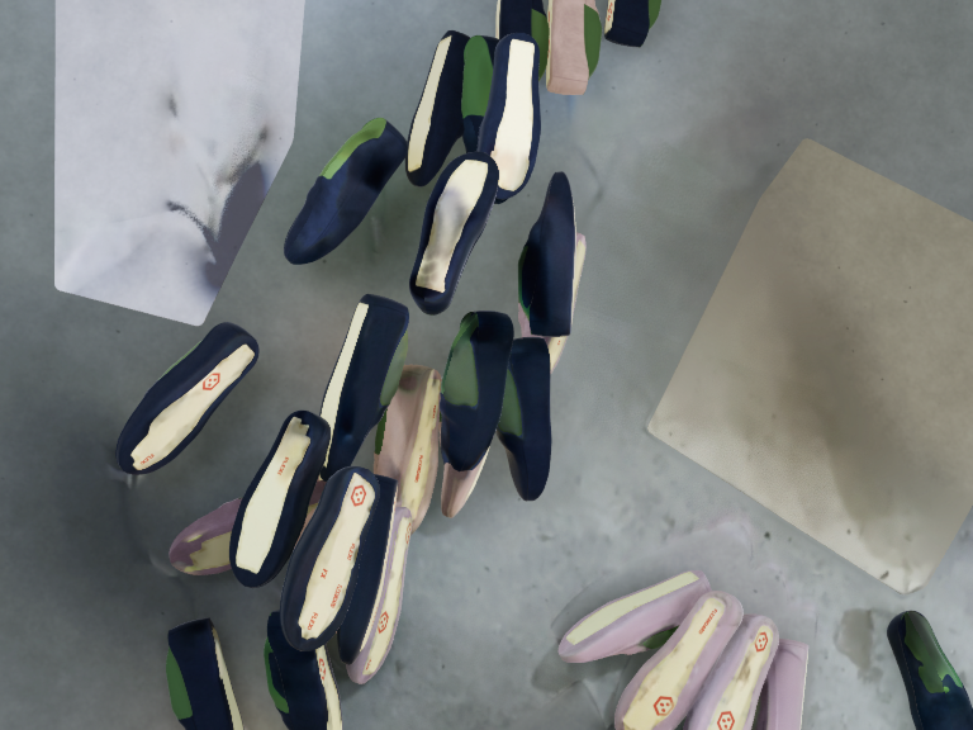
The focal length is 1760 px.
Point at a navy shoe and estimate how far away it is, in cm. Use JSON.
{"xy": [915, 654], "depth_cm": 249.9}
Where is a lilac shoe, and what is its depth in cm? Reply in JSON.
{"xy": [708, 626], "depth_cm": 244.2}
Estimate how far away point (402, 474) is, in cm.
244.2
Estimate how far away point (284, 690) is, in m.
2.305
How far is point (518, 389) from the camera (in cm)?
245.0
